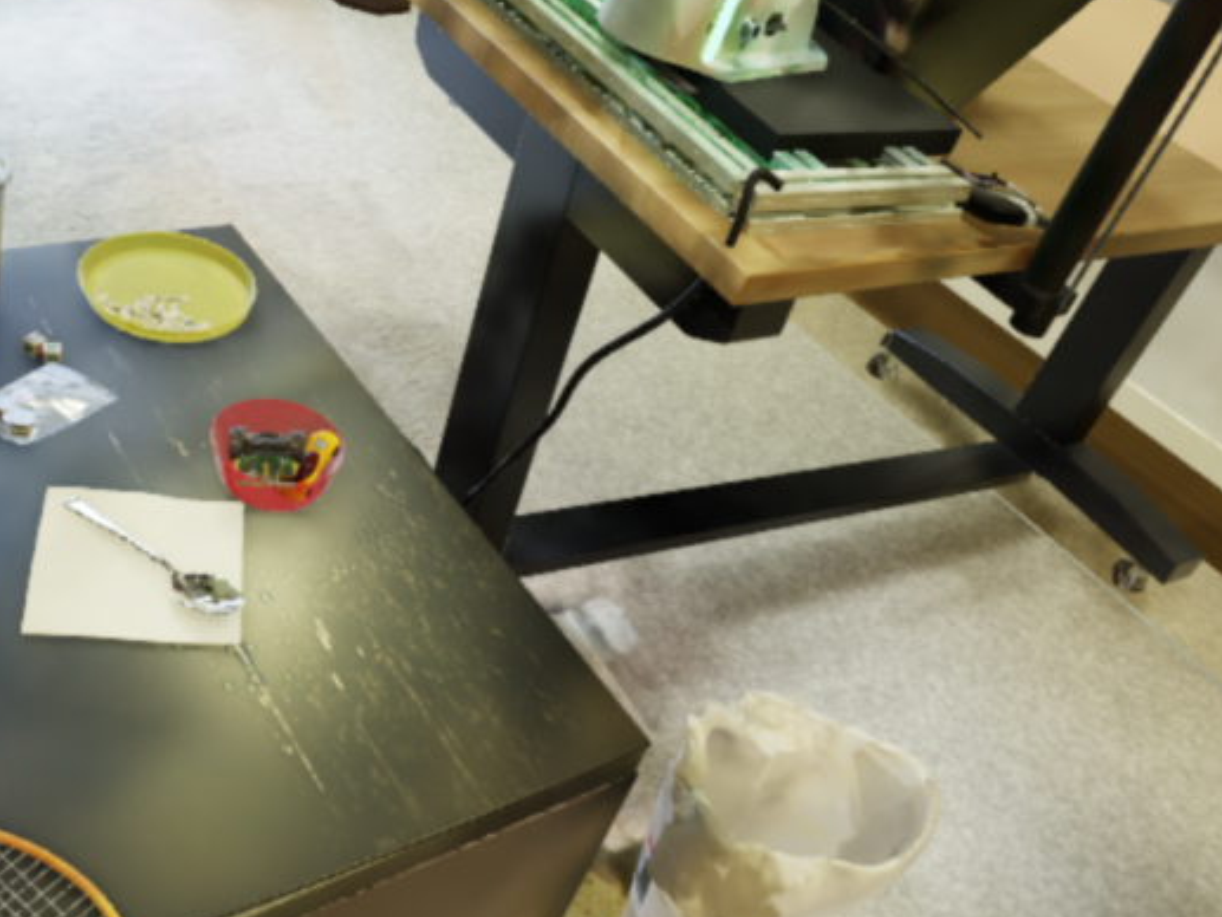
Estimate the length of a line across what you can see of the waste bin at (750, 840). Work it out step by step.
Actual size ~ 20.0 cm
Edge pixels: (648, 832), (869, 900)
Apparent size = sqrt((869 - 648)**2 + (900 - 832)**2) = 231 px
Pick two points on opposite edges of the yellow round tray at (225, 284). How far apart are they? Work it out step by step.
Actual size ~ 17.9 cm
Edge pixels: (80, 287), (254, 287)
Apparent size = 254 - 80 = 174 px
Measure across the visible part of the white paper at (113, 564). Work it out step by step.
Actual size ~ 16.6 cm
Edge pixels: (33, 559), (240, 572)
Apparent size = sqrt((240 - 33)**2 + (572 - 559)**2) = 207 px
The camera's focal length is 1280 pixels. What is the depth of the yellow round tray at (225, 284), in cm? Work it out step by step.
Depth = focal length * actual size / apparent size = 1280 * 17.9 / 174 = 131.7 cm
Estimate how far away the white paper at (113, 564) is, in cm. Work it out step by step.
Depth = focal length * actual size / apparent size = 1280 * 16.6 / 207 = 102.6 cm
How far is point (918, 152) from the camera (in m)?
1.136
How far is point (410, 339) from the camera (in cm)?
209.1
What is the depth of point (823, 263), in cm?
100.7
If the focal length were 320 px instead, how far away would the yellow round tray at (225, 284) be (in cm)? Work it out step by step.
Depth = focal length * actual size / apparent size = 320 * 17.9 / 174 = 32.9 cm
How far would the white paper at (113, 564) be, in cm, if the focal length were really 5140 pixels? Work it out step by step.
Depth = focal length * actual size / apparent size = 5140 * 16.6 / 207 = 412.2 cm
